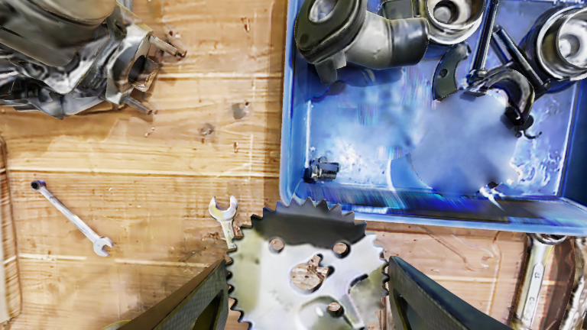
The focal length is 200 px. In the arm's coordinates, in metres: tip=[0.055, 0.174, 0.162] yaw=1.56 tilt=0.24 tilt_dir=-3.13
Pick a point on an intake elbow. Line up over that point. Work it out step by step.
Intake elbow: pixel (360, 29)
Going straight down, the gripper lands at: (304, 215)
Offset right in the image ≈ 0.042 m
Offset up in the image ≈ 0.127 m
Image right, in the arm's axes = (cos(yaw), sin(yaw)) = (cos(1.56), sin(1.56)) = (0.011, 1.000)
Image up, in the arm's axes = (-sin(yaw), cos(yaw)) = (-1.000, 0.011)
Move = offset right × image right + offset up × image up = 0.042 × (0.011, 1.000) + 0.127 × (-1.000, 0.011) = (-0.127, 0.043) m
Goal = tip + move = (0.055, 0.174) + (-0.127, 0.043) = (-0.072, 0.217) m
Distance to move = √((-0.127)² + 0.043²) = 0.134 m
Lined up before moving (within 0.02 m)? 0.134 ≥ 0.02, so no
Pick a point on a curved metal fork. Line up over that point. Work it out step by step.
Curved metal fork: pixel (524, 92)
Going straight down, the gripper lands at: (304, 215)
Offset right in the image ≈ 0.191 m
Offset up in the image ≈ 0.091 m
Image right, in the arm's axes = (cos(yaw), sin(yaw)) = (cos(1.56), sin(1.56)) = (0.011, 1.000)
Image up, in the arm's axes = (-sin(yaw), cos(yaw)) = (-1.000, 0.011)
Move = offset right × image right + offset up × image up = 0.191 × (0.011, 1.000) + 0.091 × (-1.000, 0.011) = (-0.089, 0.192) m
Goal = tip + move = (0.055, 0.174) + (-0.089, 0.192) = (-0.034, 0.366) m
Distance to move = √((-0.089)² + 0.192²) = 0.212 m
Lined up before moving (within 0.02 m)? 0.212 ≥ 0.02, so no
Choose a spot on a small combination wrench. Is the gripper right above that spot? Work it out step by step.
Small combination wrench: pixel (99, 243)
Going straight down, the gripper lands at: (304, 215)
Offset right in the image ≈ -0.220 m
Offset up in the image ≈ -0.036 m
Image right, in the arm's axes = (cos(yaw), sin(yaw)) = (cos(1.56), sin(1.56)) = (0.011, 1.000)
Image up, in the arm's axes = (-sin(yaw), cos(yaw)) = (-1.000, 0.011)
Move = offset right × image right + offset up × image up = -0.220 × (0.011, 1.000) + (-0.036) × (-1.000, 0.011) = (0.034, -0.220) m
Goal = tip + move = (0.055, 0.174) + (0.034, -0.220) = (0.089, -0.046) m
Distance to move = √(0.034² + (-0.220)²) = 0.223 m
Lined up (within 0.02 m)? 0.223 ≥ 0.02, so no
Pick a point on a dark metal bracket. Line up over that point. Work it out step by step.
Dark metal bracket: pixel (452, 57)
Going straight down, the gripper lands at: (304, 215)
Offset right in the image ≈ 0.137 m
Offset up in the image ≈ 0.126 m
Image right, in the arm's axes = (cos(yaw), sin(yaw)) = (cos(1.56), sin(1.56)) = (0.011, 1.000)
Image up, in the arm's axes = (-sin(yaw), cos(yaw)) = (-1.000, 0.011)
Move = offset right × image right + offset up × image up = 0.137 × (0.011, 1.000) + 0.126 × (-1.000, 0.011) = (-0.124, 0.138) m
Goal = tip + move = (0.055, 0.174) + (-0.124, 0.138) = (-0.069, 0.312) m
Distance to move = √((-0.124)² + 0.138²) = 0.186 m
Lined up before moving (within 0.02 m)? 0.186 ≥ 0.02, so no
